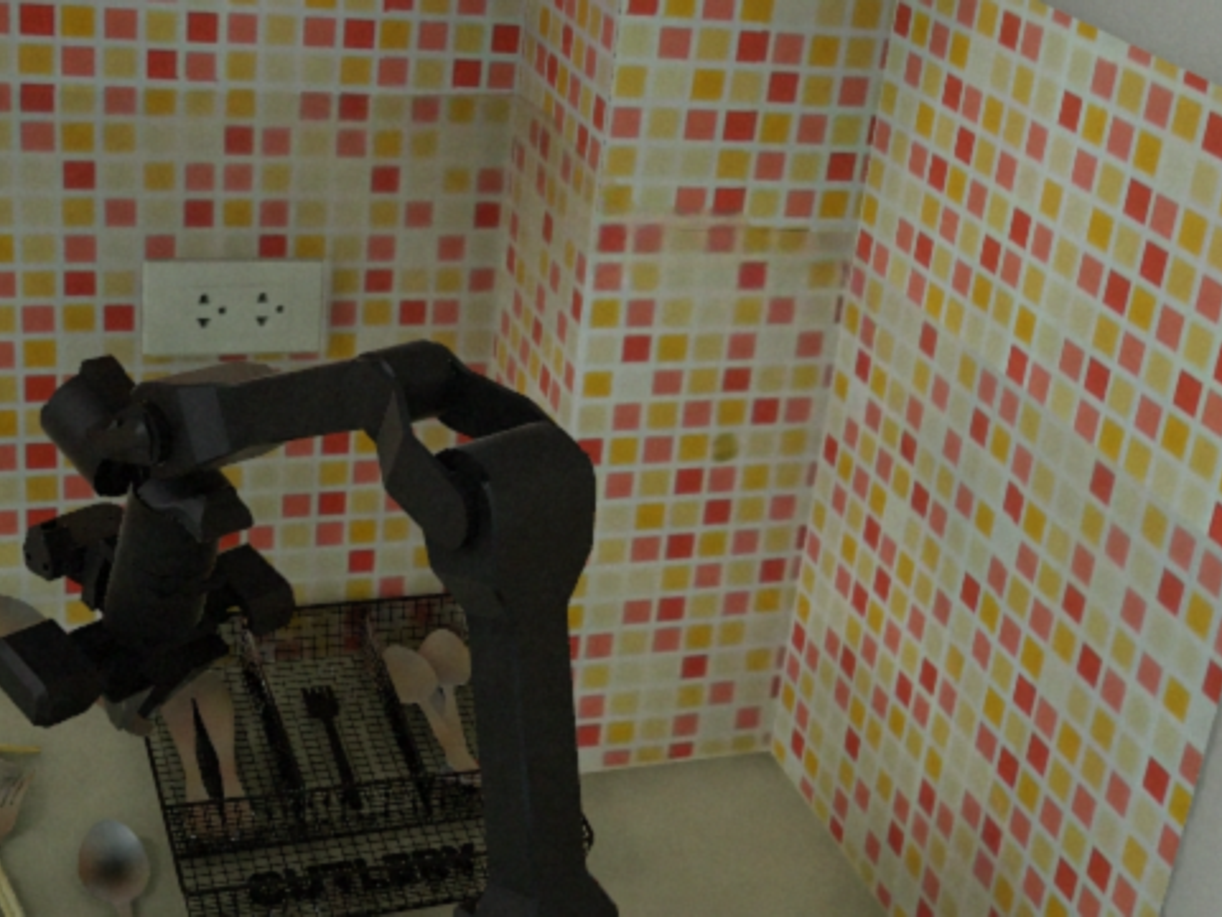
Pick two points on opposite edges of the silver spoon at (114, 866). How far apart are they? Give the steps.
Real span ≈ 4.8 cm
Endpoints: (79, 850), (147, 882)
Span in pixels = sqrt((147 - 79)^2 + (882 - 850)^2) = 75 px
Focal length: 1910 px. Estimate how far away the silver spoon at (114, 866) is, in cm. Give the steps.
Depth = focal length * real span / span in pixels = 1910 * 4.8 / 75 = 122.2 cm
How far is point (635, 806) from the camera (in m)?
1.34
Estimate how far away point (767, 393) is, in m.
1.29
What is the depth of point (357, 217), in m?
1.31
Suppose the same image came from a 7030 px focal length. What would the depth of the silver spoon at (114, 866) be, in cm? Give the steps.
Depth = focal length * real span / span in pixels = 7030 * 4.8 / 75 = 449.9 cm
